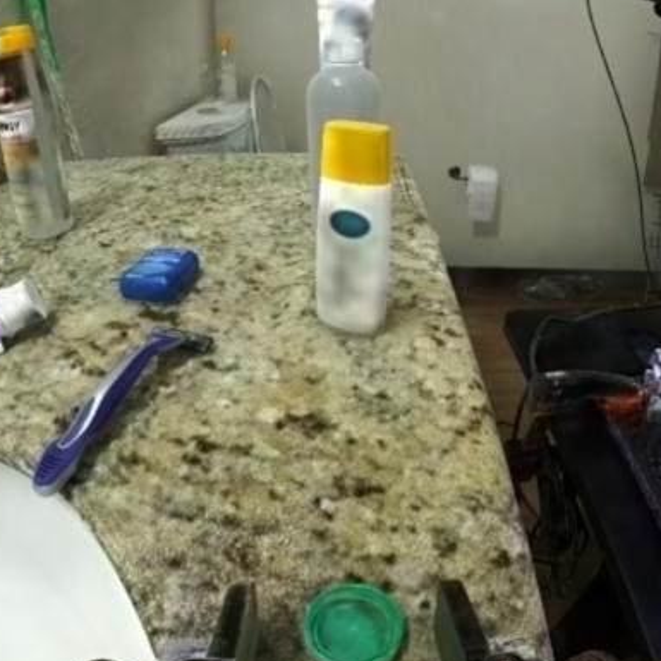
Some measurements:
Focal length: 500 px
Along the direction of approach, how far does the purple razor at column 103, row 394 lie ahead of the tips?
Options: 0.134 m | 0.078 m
0.078 m
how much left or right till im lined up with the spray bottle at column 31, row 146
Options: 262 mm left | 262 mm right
262 mm left
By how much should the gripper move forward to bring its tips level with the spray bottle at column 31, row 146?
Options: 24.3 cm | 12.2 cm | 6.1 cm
24.3 cm
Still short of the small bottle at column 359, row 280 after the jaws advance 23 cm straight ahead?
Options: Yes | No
No
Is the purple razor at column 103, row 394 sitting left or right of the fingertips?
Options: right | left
left
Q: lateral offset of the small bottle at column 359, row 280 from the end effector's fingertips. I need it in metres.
0.011 m right
